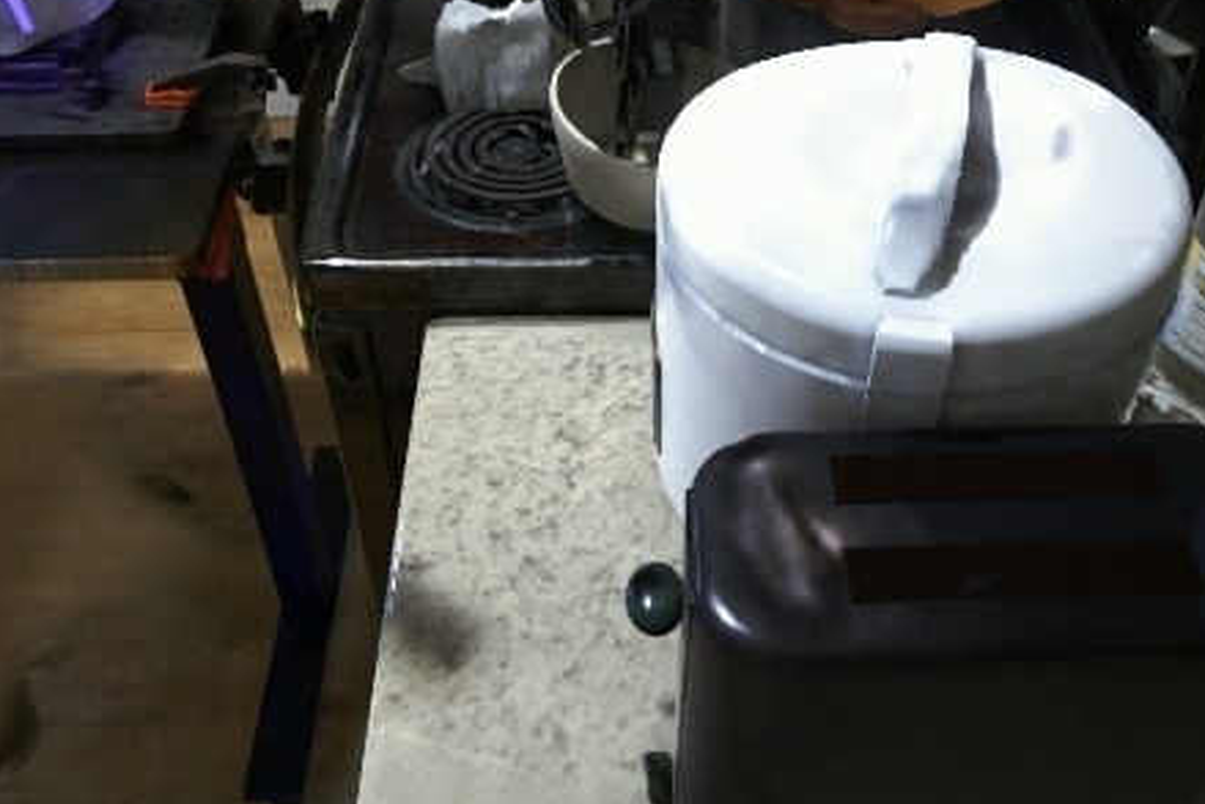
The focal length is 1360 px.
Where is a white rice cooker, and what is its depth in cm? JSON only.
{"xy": [1058, 248], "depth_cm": 61.9}
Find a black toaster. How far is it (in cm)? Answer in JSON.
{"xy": [970, 673], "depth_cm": 54.2}
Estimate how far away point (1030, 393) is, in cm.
62.2
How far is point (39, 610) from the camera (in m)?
1.919
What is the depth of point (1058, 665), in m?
0.541
